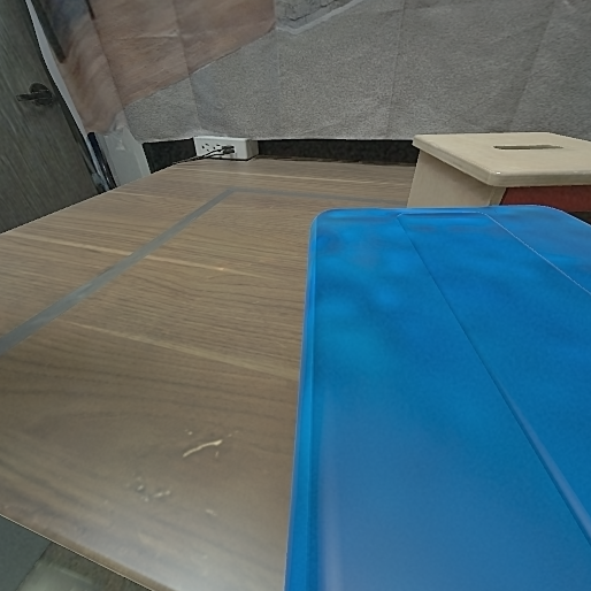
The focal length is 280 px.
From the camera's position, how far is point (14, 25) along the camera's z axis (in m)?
1.155

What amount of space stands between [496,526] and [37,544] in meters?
1.204

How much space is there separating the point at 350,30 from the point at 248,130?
0.891ft

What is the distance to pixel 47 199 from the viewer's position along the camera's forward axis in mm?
1411

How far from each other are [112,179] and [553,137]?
208.2 cm

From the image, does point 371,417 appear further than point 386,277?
No

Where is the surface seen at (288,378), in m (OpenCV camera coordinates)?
(-0.005, 0.056, 0.194)

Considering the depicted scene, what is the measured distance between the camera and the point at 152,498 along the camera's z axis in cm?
14.2

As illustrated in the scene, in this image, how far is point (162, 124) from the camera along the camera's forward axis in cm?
67.7

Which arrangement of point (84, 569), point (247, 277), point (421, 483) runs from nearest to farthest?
point (421, 483) → point (247, 277) → point (84, 569)

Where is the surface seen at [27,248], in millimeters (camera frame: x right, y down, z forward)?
(-328, -58, 341)

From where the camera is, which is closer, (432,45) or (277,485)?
(277,485)

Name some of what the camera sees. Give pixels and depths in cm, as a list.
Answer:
- wooden box (450, 156): 23.3 cm

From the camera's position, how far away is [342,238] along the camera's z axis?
82mm

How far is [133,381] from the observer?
0.637ft

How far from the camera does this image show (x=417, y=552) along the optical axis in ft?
0.091

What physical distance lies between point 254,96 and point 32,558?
1285 mm

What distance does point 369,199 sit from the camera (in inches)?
17.97
